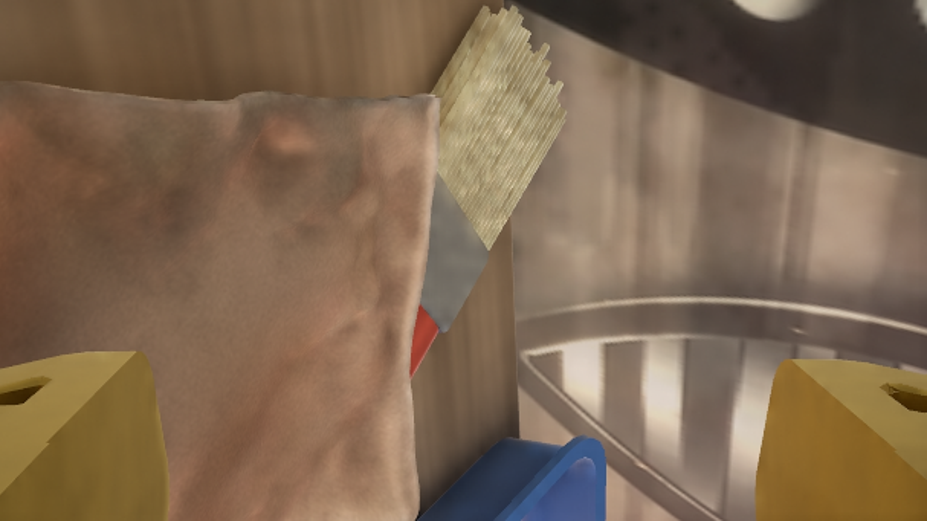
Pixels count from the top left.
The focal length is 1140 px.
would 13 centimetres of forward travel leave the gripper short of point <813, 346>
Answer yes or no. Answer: yes
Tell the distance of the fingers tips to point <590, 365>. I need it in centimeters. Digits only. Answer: 43.7
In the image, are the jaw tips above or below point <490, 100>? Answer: below
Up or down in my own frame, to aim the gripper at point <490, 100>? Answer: down
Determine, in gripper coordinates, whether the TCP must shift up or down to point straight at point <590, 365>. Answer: down
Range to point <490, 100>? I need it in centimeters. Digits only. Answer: 31.7
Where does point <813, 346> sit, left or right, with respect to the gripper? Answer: right
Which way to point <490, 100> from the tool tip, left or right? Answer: right
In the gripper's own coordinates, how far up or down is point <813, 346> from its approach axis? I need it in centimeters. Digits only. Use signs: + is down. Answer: 19.5
